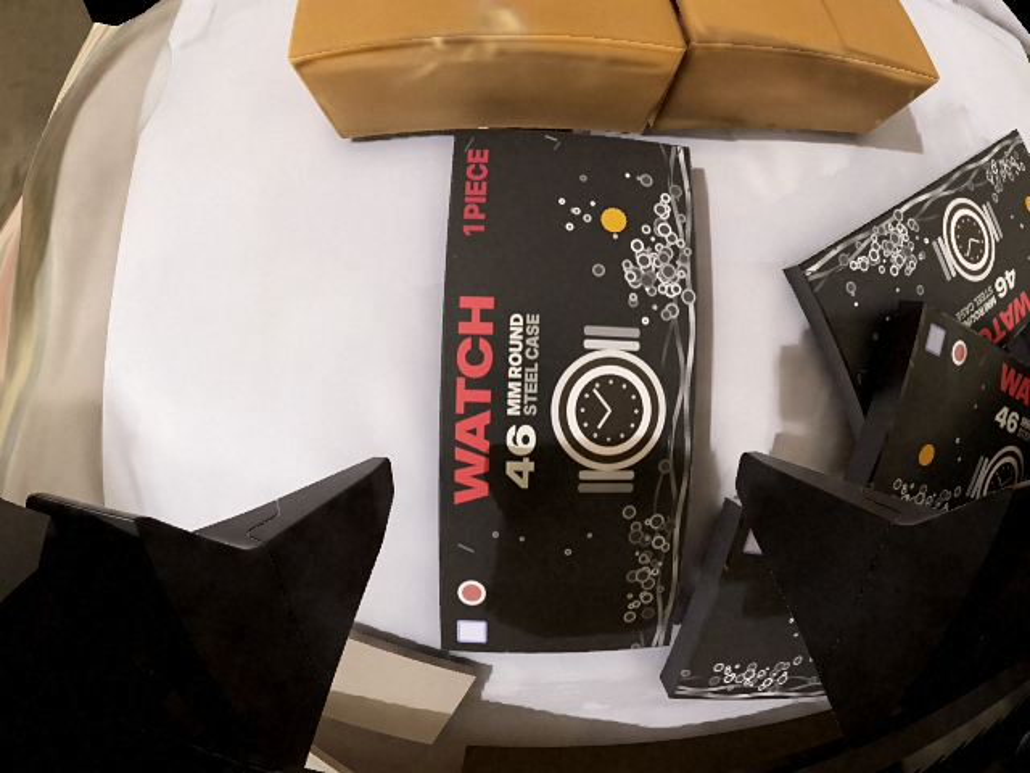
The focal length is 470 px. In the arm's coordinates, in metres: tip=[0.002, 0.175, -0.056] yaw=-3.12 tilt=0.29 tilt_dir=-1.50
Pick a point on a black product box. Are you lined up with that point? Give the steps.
Black product box: at (530, 479)
Where the gripper would land: (561, 456)
Offset right in the image ~ -0.010 m
Offset up in the image ~ -0.007 m
Image right, in the arm's axes = (cos(yaw), sin(yaw)) = (cos(-3.12), sin(-3.12)) = (-1.000, -0.022)
Image up, in the arm's axes = (-sin(yaw), cos(yaw)) = (0.022, -1.000)
Move = offset right * image right + offset up * image up = -0.010 * (-1.000, -0.022) + (-0.007) * (0.022, -1.000) = (0.010, 0.007) m
Target = tip + move = (0.002, 0.175) + (0.010, 0.007) = (0.012, 0.182) m
Distance to move = sqrt(0.010**2 + 0.007**2) = 0.012 m
Lined up (within 0.02 m)? 0.012 < 0.02, so yes
